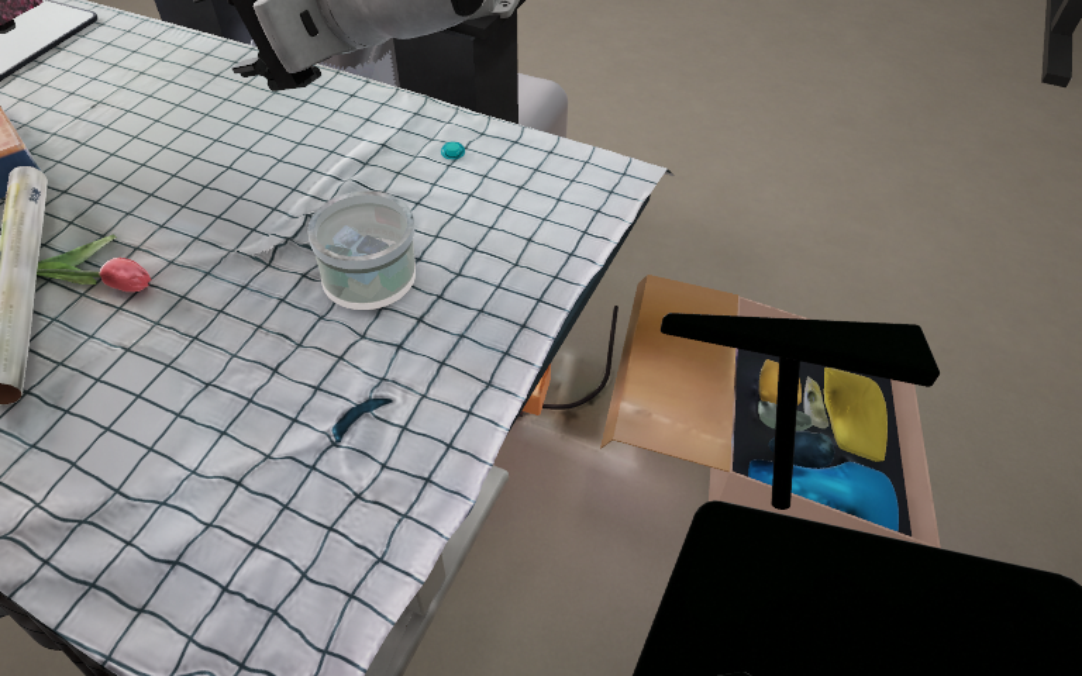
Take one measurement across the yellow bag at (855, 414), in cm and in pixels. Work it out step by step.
Physical size: about 10.2 cm
Edge pixels: (828, 414), (887, 414)
Size in pixels = 887 - 828 = 59 px
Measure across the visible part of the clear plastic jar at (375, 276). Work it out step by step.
Physical size: about 9.3 cm
Edge pixels: (322, 285), (415, 271)
Size in pixels = sqrt((415 - 322)^2 + (285 - 271)^2) = 94 px
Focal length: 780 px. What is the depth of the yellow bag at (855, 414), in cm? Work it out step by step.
Distance from the camera = focal length * physical size / size in pixels = 780 * 10.2 / 59 = 134.8 cm
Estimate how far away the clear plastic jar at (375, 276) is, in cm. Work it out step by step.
Distance from the camera = focal length * physical size / size in pixels = 780 * 9.3 / 94 = 77.2 cm
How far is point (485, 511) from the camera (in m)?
1.422
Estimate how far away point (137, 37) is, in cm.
111.5
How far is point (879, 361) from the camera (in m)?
0.871
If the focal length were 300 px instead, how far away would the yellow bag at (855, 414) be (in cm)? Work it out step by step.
Distance from the camera = focal length * physical size / size in pixels = 300 * 10.2 / 59 = 51.9 cm
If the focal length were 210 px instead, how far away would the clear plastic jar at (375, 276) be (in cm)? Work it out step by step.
Distance from the camera = focal length * physical size / size in pixels = 210 * 9.3 / 94 = 20.8 cm
